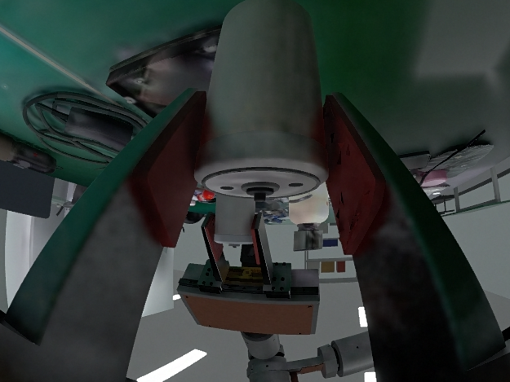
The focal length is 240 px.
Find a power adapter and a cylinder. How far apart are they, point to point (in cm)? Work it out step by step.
Power adapter: at (117, 134), depth: about 23.0 cm
Cylinder: at (260, 58), depth: about 5.7 cm
Offset across the image: about 16.3 cm
Depth offset = 23.0 - 5.7 = 17.3 cm
Total distance = sqrt(offset across the image^2 + depth offset^2) = sqrt(16.3^2 + 17.3^2) = 23.8 cm
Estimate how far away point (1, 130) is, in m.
0.226
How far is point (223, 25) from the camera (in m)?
0.072
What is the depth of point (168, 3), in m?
0.107
